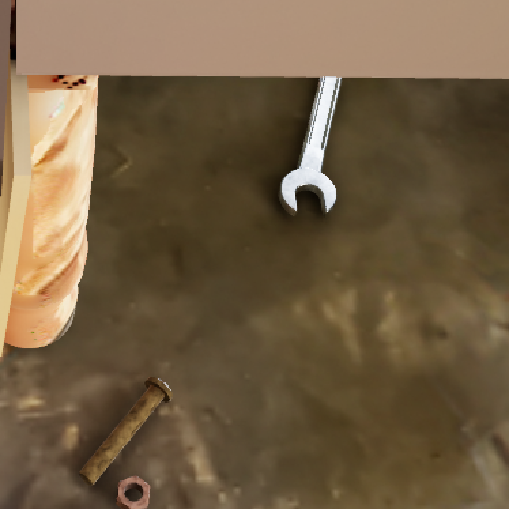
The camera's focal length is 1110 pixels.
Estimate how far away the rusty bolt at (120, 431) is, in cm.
57.3
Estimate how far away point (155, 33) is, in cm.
24.5
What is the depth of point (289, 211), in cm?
67.8
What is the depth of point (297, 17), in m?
0.245
